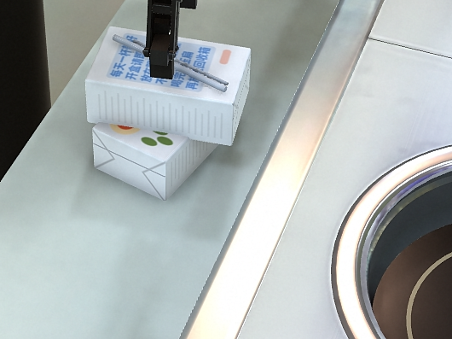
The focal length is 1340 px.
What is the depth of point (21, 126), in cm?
129.7
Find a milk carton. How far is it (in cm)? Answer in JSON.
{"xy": [207, 98], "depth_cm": 90.8}
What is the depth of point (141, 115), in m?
0.93
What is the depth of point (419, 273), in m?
0.81
